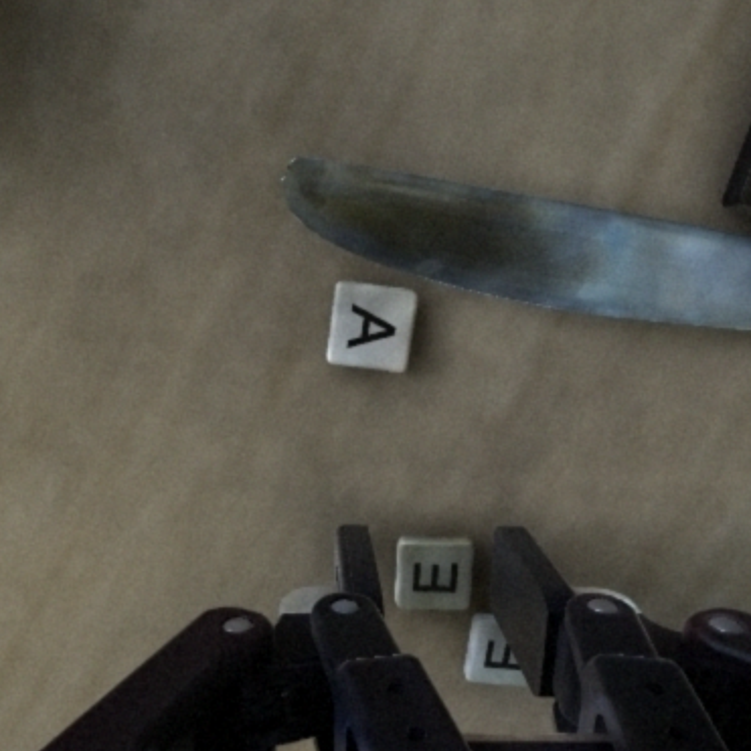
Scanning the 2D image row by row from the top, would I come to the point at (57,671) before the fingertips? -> No.
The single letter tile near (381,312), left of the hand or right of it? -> My answer: left.
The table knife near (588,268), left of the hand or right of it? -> My answer: right.
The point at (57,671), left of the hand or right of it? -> My answer: left.
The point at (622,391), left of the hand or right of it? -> My answer: right.
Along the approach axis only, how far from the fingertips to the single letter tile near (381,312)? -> About 0.008 meters, forward only.
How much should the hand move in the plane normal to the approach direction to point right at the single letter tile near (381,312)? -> It's 0.012 meters to the left and 0.058 meters up.
